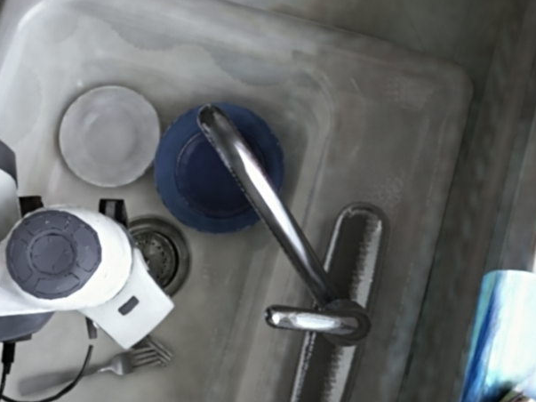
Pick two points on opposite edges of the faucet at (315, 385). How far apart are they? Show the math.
Physical size ≈ 6.2 cm
Edges: (292, 380), (351, 394)
Apparent size = sqrt((351 - 292)^2 + (394 - 380)^2) = 61 px
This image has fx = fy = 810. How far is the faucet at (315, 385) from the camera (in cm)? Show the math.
Distance = focal length * physical size / apparent size = 810 * 6.2 / 61 = 82.3 cm
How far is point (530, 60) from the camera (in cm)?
83.5
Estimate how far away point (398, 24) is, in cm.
93.2
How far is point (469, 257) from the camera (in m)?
0.84
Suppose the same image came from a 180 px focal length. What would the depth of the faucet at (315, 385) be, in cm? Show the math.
Distance = focal length * physical size / apparent size = 180 * 6.2 / 61 = 18.3 cm
